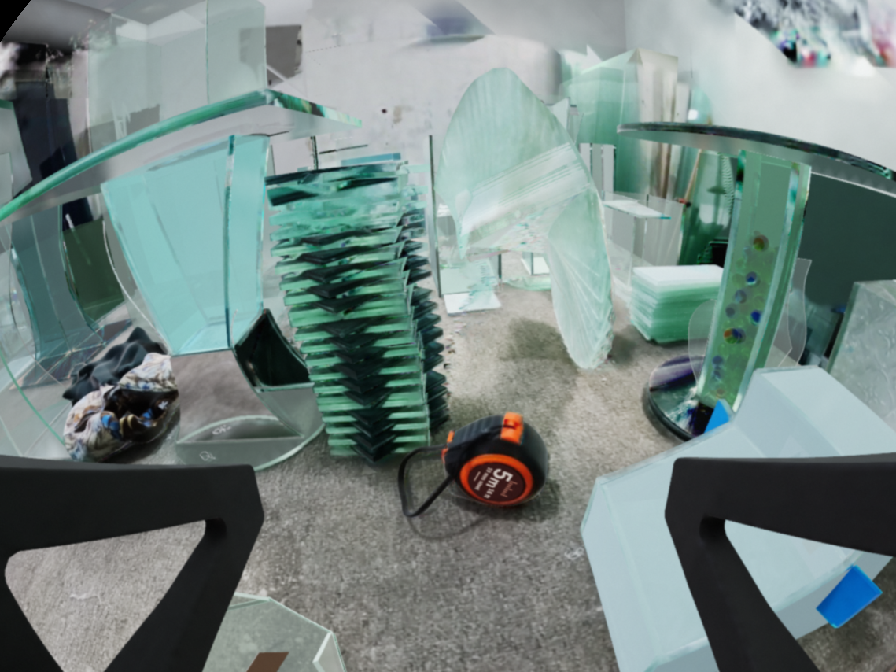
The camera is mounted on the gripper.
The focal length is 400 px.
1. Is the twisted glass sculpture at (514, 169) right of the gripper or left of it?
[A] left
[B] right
B
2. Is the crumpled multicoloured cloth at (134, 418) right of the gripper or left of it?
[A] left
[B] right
A
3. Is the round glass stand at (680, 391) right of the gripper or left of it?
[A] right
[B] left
A
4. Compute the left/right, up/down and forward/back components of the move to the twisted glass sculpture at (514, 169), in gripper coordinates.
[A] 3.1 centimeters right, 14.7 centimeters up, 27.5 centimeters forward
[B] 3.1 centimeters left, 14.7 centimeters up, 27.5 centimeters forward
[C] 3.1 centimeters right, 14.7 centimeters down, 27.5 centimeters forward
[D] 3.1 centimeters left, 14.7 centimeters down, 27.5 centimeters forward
A
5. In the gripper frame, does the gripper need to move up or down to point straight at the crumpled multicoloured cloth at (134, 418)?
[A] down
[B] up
A
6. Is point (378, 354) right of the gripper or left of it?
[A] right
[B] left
B
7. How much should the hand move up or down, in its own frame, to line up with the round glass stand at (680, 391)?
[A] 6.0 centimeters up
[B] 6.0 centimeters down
B
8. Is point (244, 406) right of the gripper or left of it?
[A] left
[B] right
A
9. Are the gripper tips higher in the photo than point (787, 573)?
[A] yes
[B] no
A
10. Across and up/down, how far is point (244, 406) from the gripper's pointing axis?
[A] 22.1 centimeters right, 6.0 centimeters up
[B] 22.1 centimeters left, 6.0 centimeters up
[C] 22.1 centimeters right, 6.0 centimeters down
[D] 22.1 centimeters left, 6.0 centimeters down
D
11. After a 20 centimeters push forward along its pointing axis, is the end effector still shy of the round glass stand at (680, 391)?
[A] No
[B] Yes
B
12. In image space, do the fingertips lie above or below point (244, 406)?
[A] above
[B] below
B
